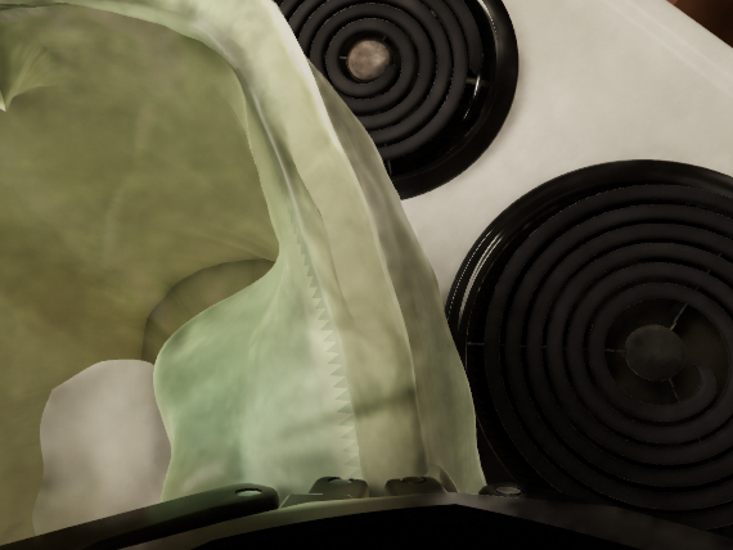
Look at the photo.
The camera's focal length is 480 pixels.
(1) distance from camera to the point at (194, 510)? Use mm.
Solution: Roughly 82 mm
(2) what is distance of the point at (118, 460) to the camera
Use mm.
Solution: Roughly 171 mm
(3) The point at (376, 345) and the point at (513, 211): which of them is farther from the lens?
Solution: The point at (513, 211)
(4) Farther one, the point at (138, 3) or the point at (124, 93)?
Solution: The point at (124, 93)
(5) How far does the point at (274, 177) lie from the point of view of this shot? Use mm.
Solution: Roughly 112 mm
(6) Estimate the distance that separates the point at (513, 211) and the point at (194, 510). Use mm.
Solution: Roughly 262 mm
